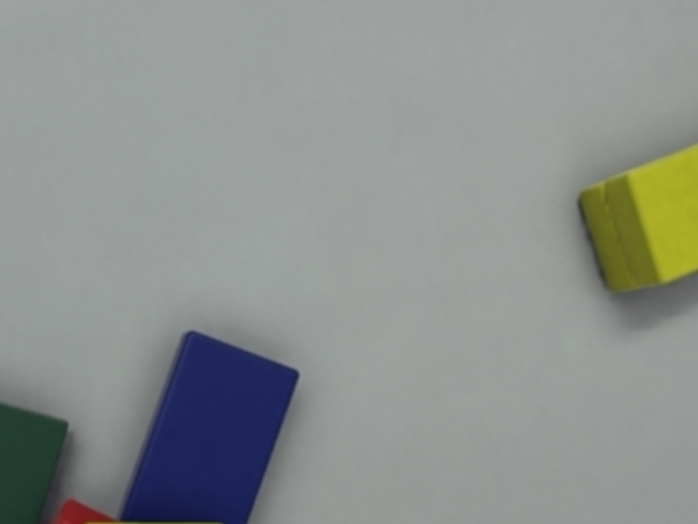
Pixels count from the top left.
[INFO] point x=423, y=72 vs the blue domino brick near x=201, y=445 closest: the blue domino brick near x=201, y=445
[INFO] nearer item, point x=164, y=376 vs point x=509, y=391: point x=164, y=376
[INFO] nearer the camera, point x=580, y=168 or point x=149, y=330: point x=149, y=330
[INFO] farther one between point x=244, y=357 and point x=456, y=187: point x=456, y=187
